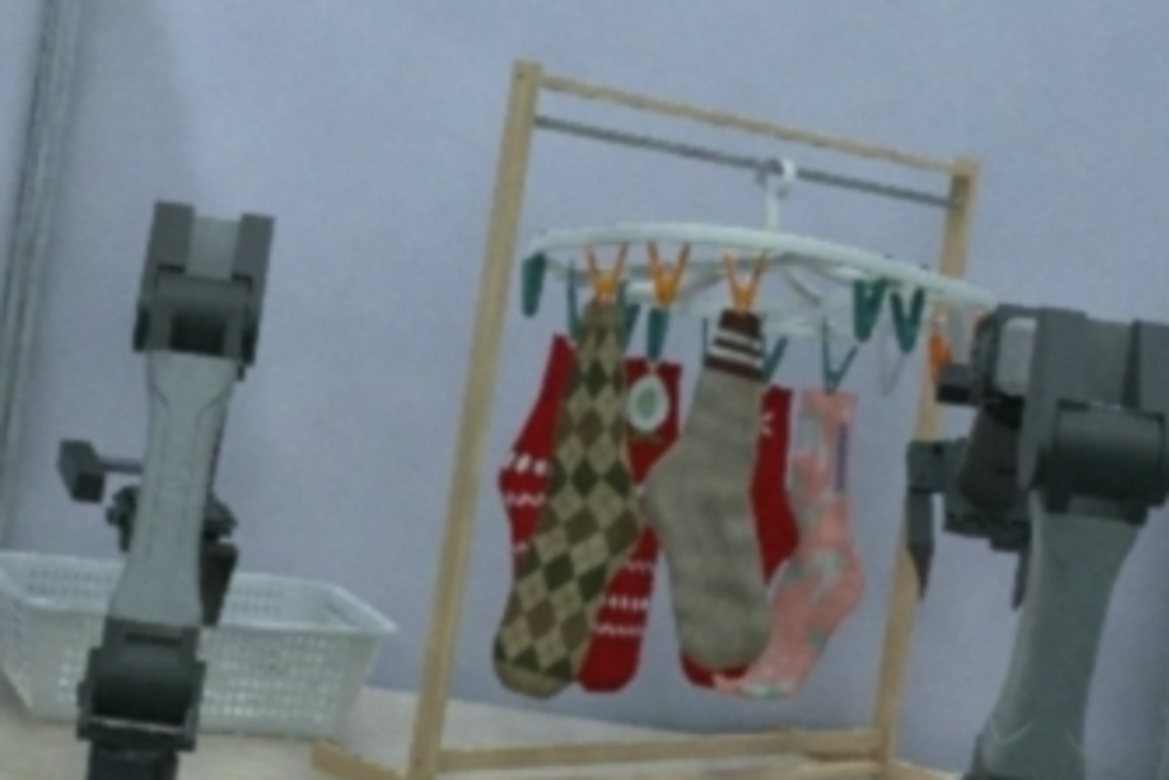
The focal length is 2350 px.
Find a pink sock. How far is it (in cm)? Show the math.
Location: (824, 424)
Edge pixels: (769, 699), (853, 421)
Apparent span = √((853 - 769)² + (699 - 421)²) = 290 px
Real span ≈ 27.5 cm
Distance from the camera = focal length × real span / apparent span = 2350 × 27.5 / 290 = 222.8 cm
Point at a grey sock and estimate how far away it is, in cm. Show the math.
Location: (705, 540)
Edge pixels: (700, 371), (710, 671)
Apparent span = √((710 - 700)² + (671 - 371)²) = 300 px
Real span ≈ 23.8 cm
Distance from the camera = focal length × real span / apparent span = 2350 × 23.8 / 300 = 186.4 cm
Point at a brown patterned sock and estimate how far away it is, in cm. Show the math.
Location: (561, 568)
Edge pixels: (538, 698), (624, 374)
Apparent span = √((624 - 538)² + (698 - 374)²) = 335 px
Real span ≈ 27.5 cm
Distance from the camera = focal length × real span / apparent span = 2350 × 27.5 / 335 = 192.9 cm
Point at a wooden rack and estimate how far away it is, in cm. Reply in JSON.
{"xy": [376, 778], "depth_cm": 192.5}
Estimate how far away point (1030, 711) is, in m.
1.57
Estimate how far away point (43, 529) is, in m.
2.42
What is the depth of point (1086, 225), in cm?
238.5
